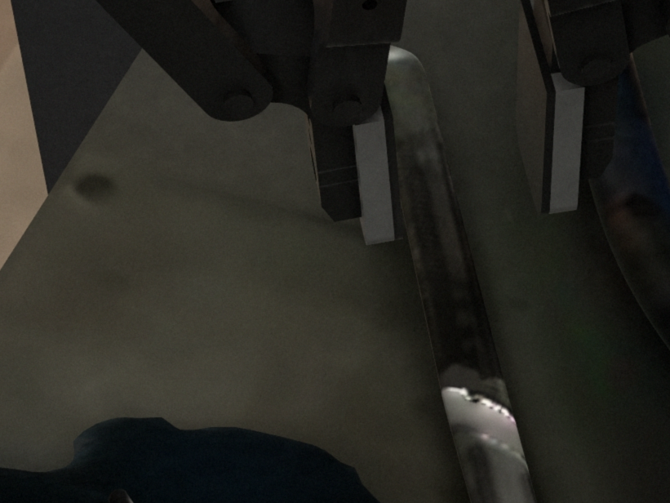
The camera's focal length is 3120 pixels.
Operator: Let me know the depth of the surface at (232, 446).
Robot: Maybe 56.4 cm.
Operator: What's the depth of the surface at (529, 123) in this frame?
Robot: Roughly 55.4 cm.
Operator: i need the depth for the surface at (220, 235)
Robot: I'd estimate 63.0 cm.
